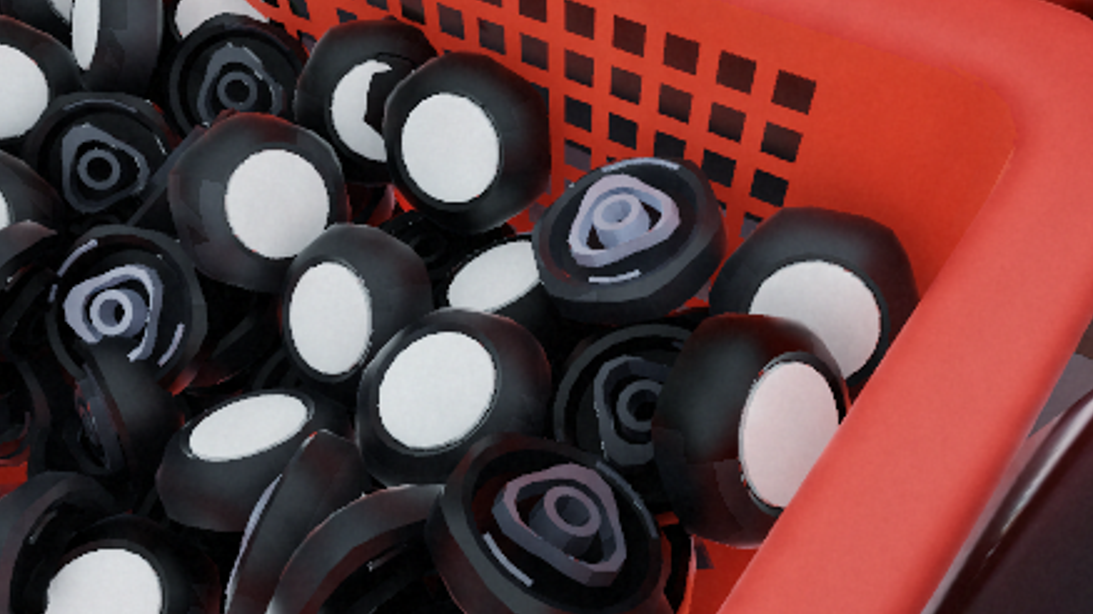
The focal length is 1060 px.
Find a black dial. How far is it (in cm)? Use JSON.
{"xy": [535, 592], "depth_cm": 11.8}
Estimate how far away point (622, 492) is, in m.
0.14
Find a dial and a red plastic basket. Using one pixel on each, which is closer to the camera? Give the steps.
Dial: pixel (233, 225), depth ≈ 17.3 cm
Red plastic basket: pixel (1036, 168), depth ≈ 11.4 cm
Compare the depths: 11.4 < 17.3
Closer to the camera: red plastic basket
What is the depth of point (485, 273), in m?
0.17
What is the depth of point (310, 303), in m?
0.17
